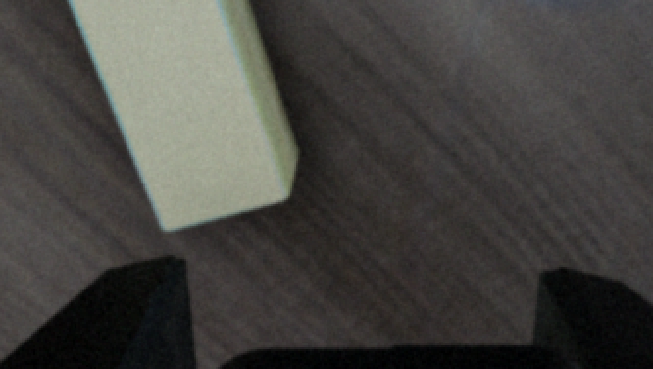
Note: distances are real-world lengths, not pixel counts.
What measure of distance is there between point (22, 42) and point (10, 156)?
0.096 ft

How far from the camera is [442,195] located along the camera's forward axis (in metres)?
0.194

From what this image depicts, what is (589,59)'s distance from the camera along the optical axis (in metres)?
0.180

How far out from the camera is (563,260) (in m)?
0.200

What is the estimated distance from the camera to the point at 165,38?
0.501 feet

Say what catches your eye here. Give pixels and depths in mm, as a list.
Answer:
- yellow rectangular block (187,20): 151 mm

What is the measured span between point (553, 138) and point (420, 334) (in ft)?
0.207

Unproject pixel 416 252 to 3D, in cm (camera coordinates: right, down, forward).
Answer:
(2.3, 1.7, 20.1)

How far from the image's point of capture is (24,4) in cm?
18.1

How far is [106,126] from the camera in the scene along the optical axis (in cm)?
19.2

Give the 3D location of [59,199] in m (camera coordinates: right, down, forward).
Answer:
(-0.067, 0.004, 0.199)

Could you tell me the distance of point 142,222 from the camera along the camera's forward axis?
201mm

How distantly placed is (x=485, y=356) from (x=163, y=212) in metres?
0.128

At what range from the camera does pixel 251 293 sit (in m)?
0.207
